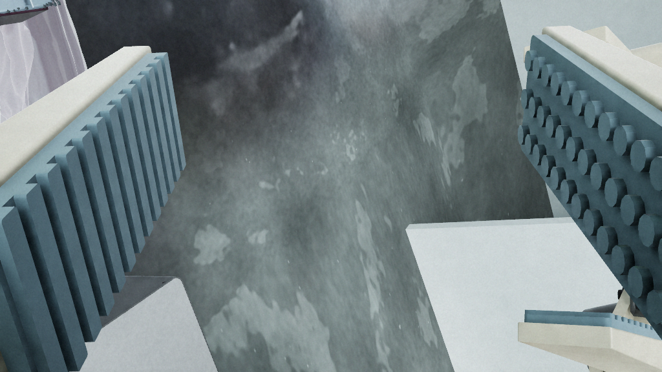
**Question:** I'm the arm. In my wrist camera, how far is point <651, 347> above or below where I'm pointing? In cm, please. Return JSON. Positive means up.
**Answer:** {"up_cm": -6.6}

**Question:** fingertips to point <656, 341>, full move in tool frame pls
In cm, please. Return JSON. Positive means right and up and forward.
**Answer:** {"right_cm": 7.5, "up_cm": -6.7, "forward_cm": 1.6}

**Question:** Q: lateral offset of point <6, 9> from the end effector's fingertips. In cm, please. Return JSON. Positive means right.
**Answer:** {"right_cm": -12.2}

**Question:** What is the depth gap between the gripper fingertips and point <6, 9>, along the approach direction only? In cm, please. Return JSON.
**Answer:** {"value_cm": 13.3}

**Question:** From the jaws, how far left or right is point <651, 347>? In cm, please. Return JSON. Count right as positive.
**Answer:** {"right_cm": 7.2}

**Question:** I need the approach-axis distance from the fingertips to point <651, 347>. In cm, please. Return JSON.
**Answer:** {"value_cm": 1.3}

